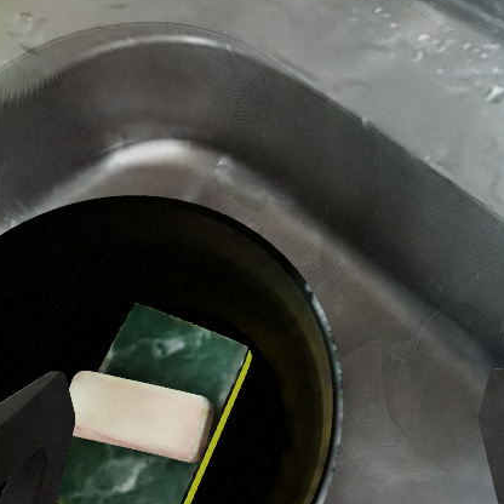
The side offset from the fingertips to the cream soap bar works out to 3 inches left.
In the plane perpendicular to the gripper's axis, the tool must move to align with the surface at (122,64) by 4 inches left and 1 inch up.
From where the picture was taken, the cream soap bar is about 11 inches away.
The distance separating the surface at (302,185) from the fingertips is 10 inches.
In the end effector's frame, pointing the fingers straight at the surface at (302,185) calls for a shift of 1 inch right and 2 inches down.
